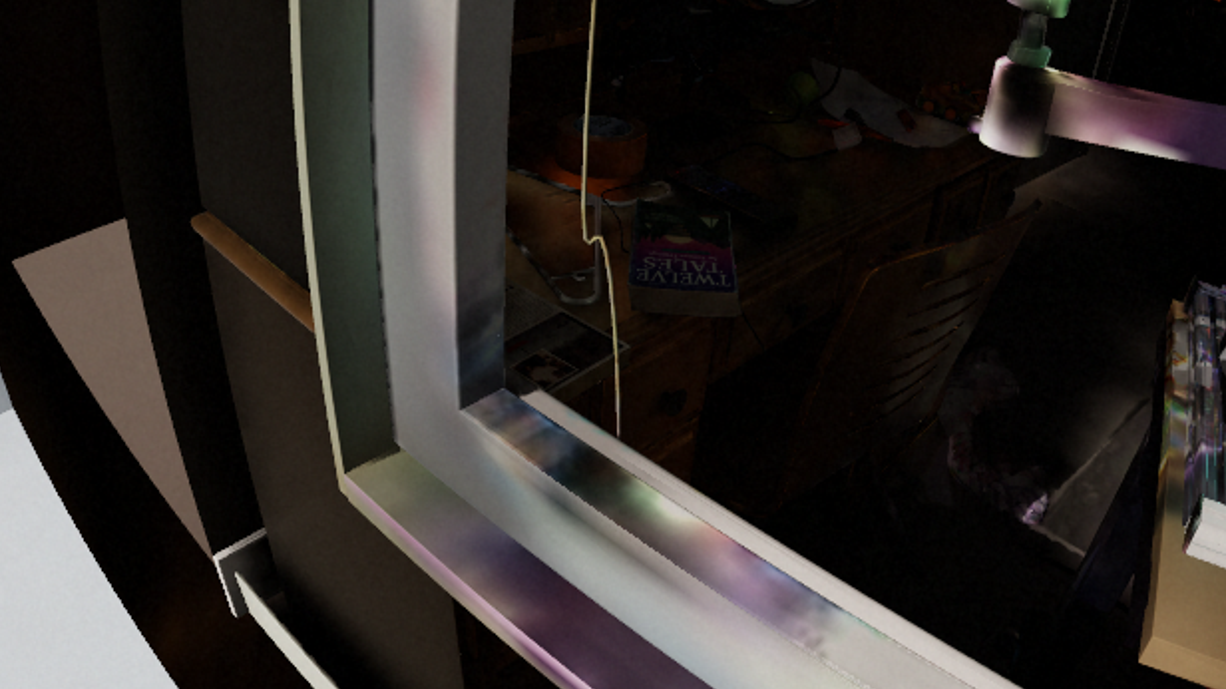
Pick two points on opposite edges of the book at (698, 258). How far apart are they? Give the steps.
Real size ~ 10.6 cm
Edges: (629, 254), (736, 261)
Size in the image = sqrt((736 - 629)**2 + (261 - 254)**2) = 107 px
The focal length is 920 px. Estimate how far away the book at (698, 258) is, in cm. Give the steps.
Distance from the camera = focal length * real size / size in the image = 920 * 10.6 / 107 = 91.1 cm
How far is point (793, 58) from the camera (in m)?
1.650
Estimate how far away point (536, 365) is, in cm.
73.9
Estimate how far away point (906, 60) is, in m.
1.649
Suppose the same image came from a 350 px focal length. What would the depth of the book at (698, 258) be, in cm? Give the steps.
Distance from the camera = focal length * real size / size in the image = 350 * 10.6 / 107 = 34.7 cm
